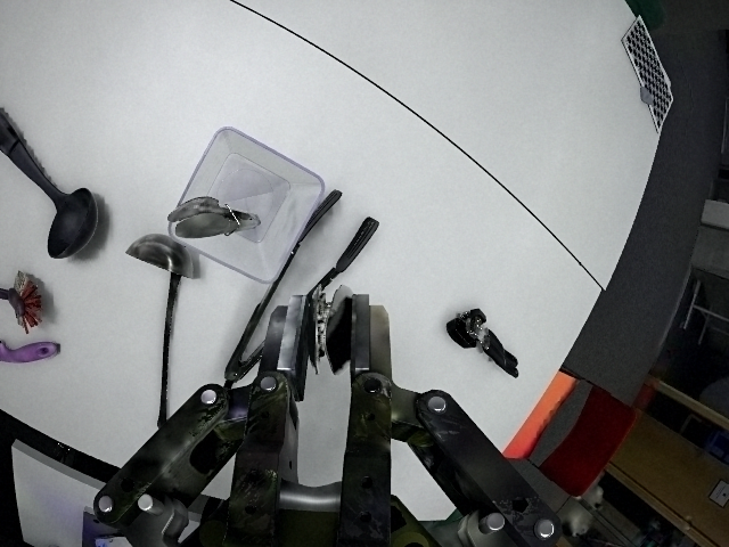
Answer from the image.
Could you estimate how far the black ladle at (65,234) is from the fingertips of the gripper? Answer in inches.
About 16.8 inches from the black ladle at (65,234).
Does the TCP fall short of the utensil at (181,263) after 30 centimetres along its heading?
No
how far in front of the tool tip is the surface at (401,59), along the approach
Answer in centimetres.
The surface at (401,59): 43.2 centimetres.
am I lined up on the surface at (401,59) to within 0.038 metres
No
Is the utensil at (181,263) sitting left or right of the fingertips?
left
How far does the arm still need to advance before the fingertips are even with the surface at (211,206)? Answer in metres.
About 0.177 metres.
